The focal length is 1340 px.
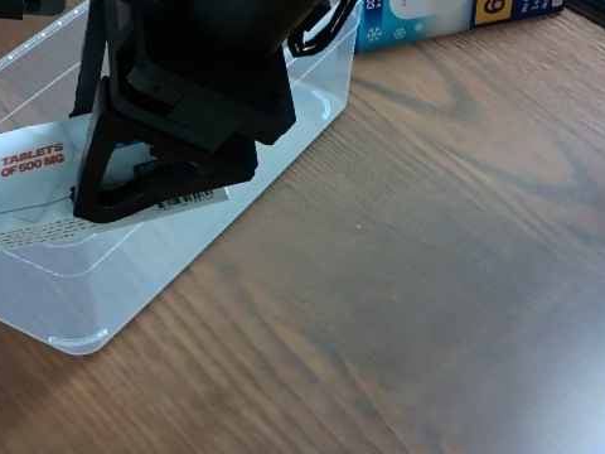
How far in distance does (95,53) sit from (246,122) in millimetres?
102

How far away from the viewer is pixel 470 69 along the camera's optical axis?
37.45 inches

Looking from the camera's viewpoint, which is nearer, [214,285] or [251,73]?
[251,73]

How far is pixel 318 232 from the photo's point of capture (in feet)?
2.67

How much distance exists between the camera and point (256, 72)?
1.679ft

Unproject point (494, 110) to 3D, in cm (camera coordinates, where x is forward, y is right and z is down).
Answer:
(91.6, 13.2, -8.0)

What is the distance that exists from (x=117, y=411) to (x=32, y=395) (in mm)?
47

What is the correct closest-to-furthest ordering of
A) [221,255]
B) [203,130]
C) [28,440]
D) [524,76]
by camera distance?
[203,130] → [28,440] → [221,255] → [524,76]

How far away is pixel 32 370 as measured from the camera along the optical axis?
2.368 ft

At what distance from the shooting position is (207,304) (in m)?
0.76

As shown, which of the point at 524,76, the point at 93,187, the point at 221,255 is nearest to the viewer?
the point at 93,187

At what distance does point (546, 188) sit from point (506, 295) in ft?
0.35

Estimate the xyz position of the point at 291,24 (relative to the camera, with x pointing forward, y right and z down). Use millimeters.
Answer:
(505, -4, -76)

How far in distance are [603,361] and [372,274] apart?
14.2 centimetres

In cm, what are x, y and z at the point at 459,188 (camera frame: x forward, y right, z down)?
(85.1, 10.0, -2.5)

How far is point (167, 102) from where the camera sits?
1.598 ft

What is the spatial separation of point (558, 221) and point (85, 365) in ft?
1.00

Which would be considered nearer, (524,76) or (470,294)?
(470,294)

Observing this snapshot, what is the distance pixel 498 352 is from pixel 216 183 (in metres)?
0.28

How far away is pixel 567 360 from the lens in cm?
74.2

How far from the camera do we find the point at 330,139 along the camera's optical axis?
0.88 meters

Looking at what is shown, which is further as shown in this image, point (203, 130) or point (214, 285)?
point (214, 285)

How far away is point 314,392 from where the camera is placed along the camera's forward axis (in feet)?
2.35
